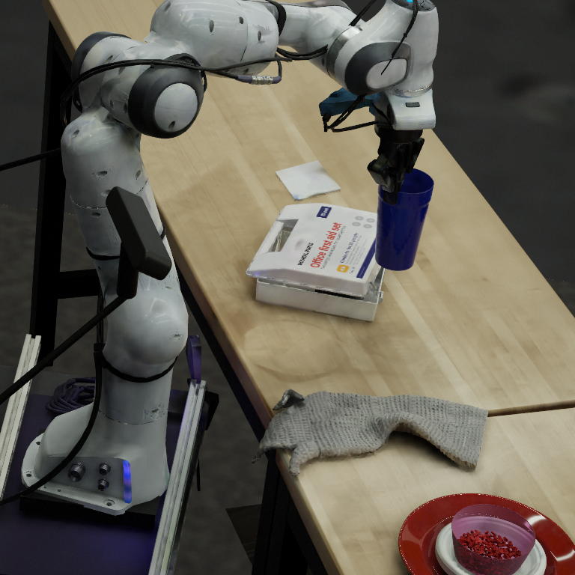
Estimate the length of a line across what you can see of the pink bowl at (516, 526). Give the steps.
True size ≈ 12.1 cm
Opposite edges: (452, 539), (535, 539)
Apparent size = 535 - 452 = 83 px
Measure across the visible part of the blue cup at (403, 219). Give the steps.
True size ≈ 7.6 cm
Opposite edges: (377, 214), (424, 223)
Apparent size = √((424 - 377)² + (223 - 214)²) = 48 px
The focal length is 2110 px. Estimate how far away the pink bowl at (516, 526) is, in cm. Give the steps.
Distance from the camera = focal length · true size / apparent size = 2110 · 12.1 / 83 = 307.6 cm
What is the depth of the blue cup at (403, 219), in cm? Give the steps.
Distance from the camera = focal length · true size / apparent size = 2110 · 7.6 / 48 = 334.1 cm
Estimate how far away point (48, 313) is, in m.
4.739
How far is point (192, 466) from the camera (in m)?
3.317
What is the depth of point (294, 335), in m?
3.400
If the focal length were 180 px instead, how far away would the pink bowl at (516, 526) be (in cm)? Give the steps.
Distance from the camera = focal length · true size / apparent size = 180 · 12.1 / 83 = 26.2 cm
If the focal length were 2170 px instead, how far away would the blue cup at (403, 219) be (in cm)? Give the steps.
Distance from the camera = focal length · true size / apparent size = 2170 · 7.6 / 48 = 343.6 cm
